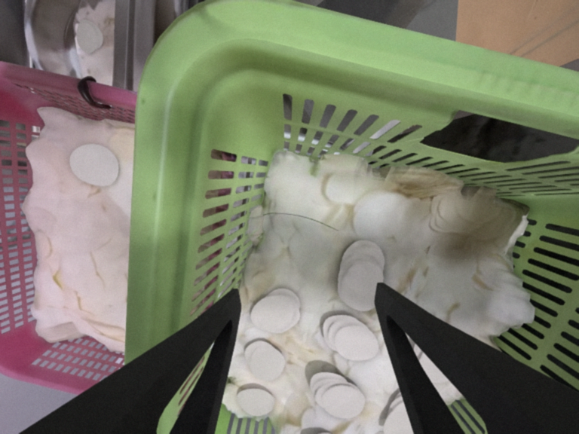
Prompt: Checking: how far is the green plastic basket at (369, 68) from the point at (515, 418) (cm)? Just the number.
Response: 12.8

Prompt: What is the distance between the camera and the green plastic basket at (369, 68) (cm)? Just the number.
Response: 10.2

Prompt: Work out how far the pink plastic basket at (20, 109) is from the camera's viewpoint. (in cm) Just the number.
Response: 24.3

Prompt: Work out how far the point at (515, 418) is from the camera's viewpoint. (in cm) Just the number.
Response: 3.9

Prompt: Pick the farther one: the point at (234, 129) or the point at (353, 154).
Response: point at (353, 154)

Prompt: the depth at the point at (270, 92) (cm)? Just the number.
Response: 13.4

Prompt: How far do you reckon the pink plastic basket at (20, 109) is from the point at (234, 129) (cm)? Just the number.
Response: 29.2

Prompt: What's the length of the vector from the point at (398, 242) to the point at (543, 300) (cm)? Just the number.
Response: 16.1

